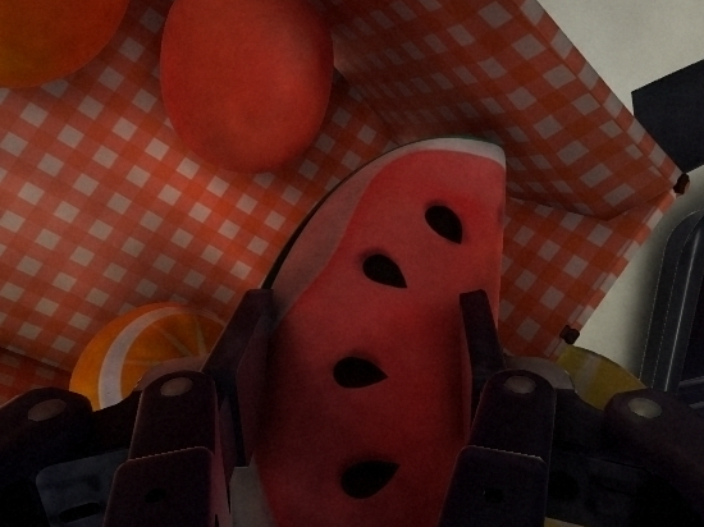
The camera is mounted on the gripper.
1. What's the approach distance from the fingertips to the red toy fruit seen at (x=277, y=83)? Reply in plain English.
Around 16 mm to go.
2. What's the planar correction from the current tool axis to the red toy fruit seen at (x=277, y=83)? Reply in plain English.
Slide 21 mm left and 53 mm up.
